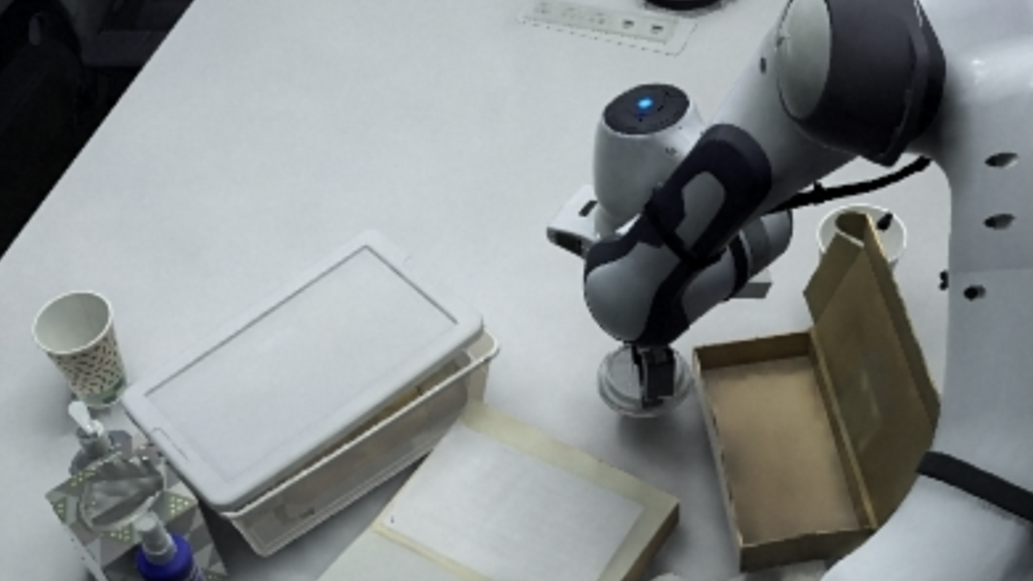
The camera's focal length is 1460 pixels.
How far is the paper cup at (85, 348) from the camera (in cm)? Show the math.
Physical size: about 7.7 cm
Opposite edges: (58, 370), (113, 328)
Size in the image = sqrt((113 - 58)^2 + (370 - 328)^2) = 69 px
Depth = focal length * physical size / size in the image = 1460 * 7.7 / 69 = 162.9 cm
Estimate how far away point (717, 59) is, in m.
1.807
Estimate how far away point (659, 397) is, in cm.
137.5
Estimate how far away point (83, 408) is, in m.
1.402
